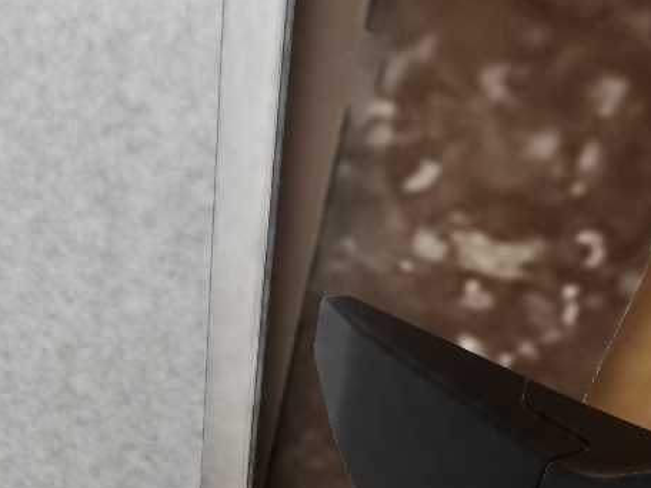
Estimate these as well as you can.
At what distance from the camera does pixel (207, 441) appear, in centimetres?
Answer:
That's 15.4 cm.
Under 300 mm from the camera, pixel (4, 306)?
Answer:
Yes
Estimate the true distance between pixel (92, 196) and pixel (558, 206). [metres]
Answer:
Approximately 0.082 m.
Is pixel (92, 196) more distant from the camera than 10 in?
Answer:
No
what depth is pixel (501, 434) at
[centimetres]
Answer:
The camera is 7.3 cm from pixel (501, 434).
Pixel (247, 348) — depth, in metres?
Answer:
That's 0.145 m.
